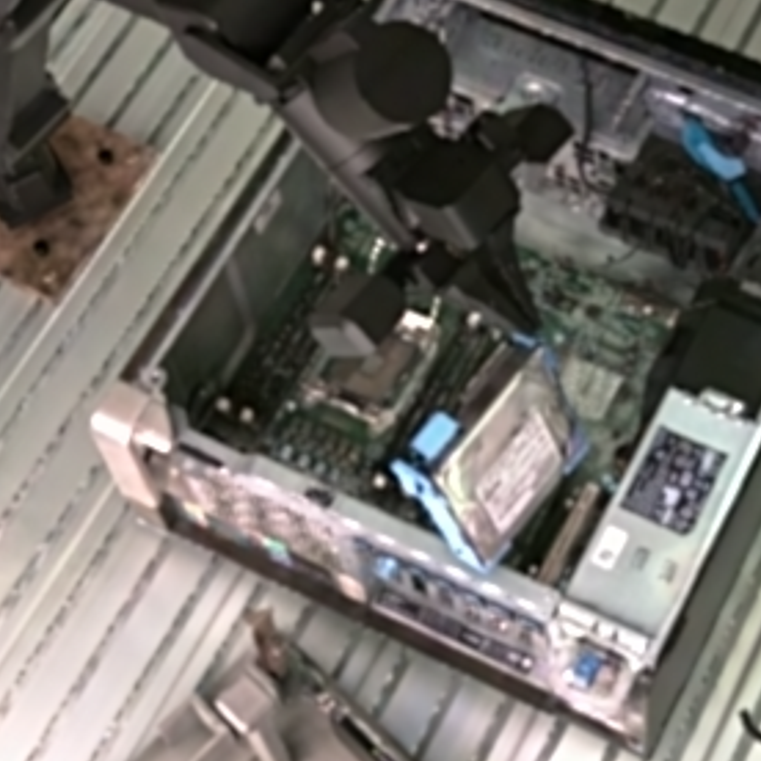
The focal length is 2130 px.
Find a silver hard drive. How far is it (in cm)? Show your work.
Location: (494, 470)
Edges: (437, 523), (556, 374)
Apparent size = √((556 - 437)² + (523 - 374)²) = 191 px
Real size ≈ 11.6 cm
Depth = focal length · real size / apparent size = 2130 · 11.6 / 191 = 129.4 cm
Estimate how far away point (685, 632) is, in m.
1.373
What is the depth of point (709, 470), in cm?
139.1
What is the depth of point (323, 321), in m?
1.190
